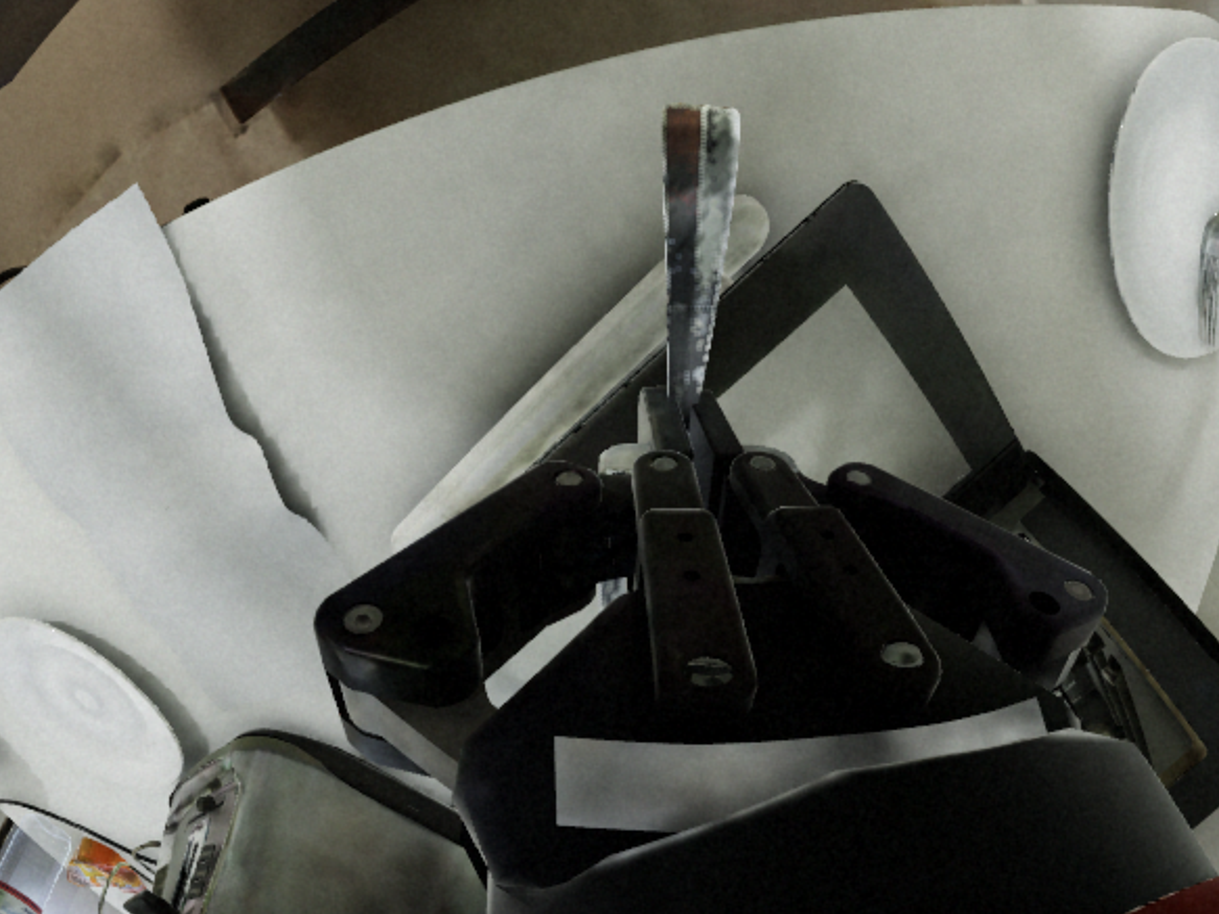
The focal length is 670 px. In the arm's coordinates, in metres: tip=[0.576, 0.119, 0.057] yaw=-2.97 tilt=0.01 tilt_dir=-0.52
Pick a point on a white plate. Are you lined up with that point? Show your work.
White plate: at (1197, 134)
Spot straight below the gripper: (641, 334)
Error right in the image: about 0.287 m
Error up in the image: about 0.124 m
Image right, in the arm's axes = (cos(yaw), sin(yaw)) = (cos(-2.97), sin(-2.97)) = (-0.985, -0.171)
Image up, in the arm's axes = (-sin(yaw), cos(yaw)) = (0.171, -0.985)
Move = error right * image right + error up * image up = 0.287 * (-0.985, -0.171) + 0.124 * (0.171, -0.985) = (-0.261, -0.171) m
Target = tip + move = (0.576, 0.119) + (-0.261, -0.171) = (0.315, -0.052) m
Distance to move = sqrt((-0.261)^2 + (-0.171)^2) = 0.312 m
Lined up (within 0.02 m)? 0.312 >= 0.02, so no
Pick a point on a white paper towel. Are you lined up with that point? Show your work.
White paper towel: at (72, 402)
Spot straight below the gripper: (641, 334)
Error right in the image: about -0.271 m
Error up in the image: about -0.039 m
Image right, in the arm's axes = (cos(yaw), sin(yaw)) = (cos(-2.97), sin(-2.97)) = (-0.985, -0.171)
Image up, in the arm's axes = (-sin(yaw), cos(yaw)) = (0.171, -0.985)
Move = error right * image right + error up * image up = -0.271 * (-0.985, -0.171) + (-0.039) * (0.171, -0.985) = (0.260, 0.085) m
Target = tip + move = (0.576, 0.119) + (0.260, 0.085) = (0.836, 0.204) m
Distance to move = sqrt(0.260^2 + 0.085^2) = 0.274 m
Lined up (within 0.02 m)? 0.274 >= 0.02, so no
